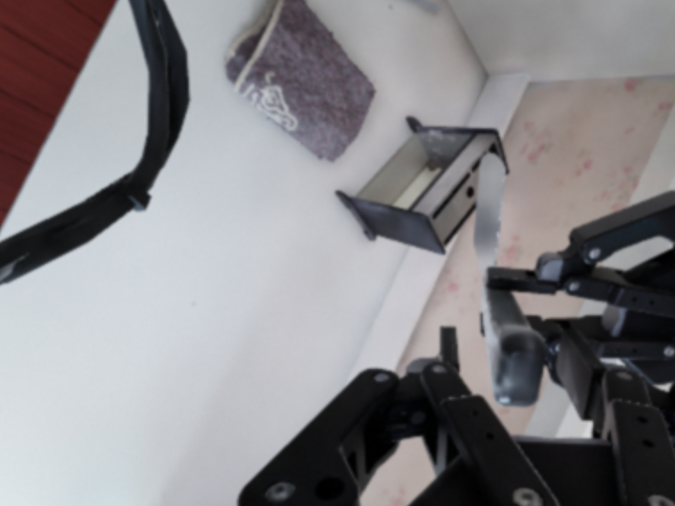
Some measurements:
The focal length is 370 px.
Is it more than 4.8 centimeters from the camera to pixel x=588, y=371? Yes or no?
yes
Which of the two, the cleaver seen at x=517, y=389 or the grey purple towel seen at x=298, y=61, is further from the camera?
The grey purple towel is further.
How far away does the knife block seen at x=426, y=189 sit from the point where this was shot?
About 60.0 centimeters.
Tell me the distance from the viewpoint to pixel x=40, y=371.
Its depth is about 54.3 centimeters.
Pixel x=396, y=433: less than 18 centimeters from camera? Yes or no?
yes
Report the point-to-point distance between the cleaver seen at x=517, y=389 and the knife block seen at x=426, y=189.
Straight line: 50.7 centimeters.
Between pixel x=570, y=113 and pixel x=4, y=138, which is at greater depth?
Pixel x=4, y=138, it's more distant.
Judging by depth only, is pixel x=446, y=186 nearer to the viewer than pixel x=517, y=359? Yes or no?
no
